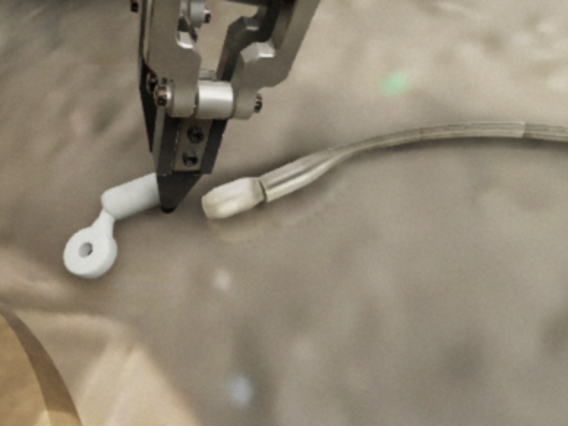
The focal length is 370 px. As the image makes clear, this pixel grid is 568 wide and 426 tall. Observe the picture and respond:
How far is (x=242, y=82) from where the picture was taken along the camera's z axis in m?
0.095

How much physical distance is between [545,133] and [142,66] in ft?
0.516

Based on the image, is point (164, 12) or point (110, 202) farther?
point (110, 202)

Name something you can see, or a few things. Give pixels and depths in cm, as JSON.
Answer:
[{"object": "white connector", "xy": [126, 193], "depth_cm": 16.0}, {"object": "cable", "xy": [246, 198], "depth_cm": 14.8}]

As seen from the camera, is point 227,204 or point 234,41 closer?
point 234,41

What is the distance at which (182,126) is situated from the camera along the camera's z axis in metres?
0.111

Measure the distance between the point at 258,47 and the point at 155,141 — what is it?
1.93 inches

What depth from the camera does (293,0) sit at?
8.5cm

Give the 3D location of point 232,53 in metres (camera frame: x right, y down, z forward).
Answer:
(-0.016, -0.045, 0.101)

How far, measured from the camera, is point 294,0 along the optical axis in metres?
0.084

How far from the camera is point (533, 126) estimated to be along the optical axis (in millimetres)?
159

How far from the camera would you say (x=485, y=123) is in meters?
0.162

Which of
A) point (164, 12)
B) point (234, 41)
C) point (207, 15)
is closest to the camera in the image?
point (164, 12)

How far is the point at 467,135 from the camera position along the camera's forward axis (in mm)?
164

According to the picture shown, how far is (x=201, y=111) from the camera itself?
0.096 metres

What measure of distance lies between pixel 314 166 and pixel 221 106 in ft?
0.216

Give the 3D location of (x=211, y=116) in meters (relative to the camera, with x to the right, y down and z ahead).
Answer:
(-0.021, -0.027, 0.099)
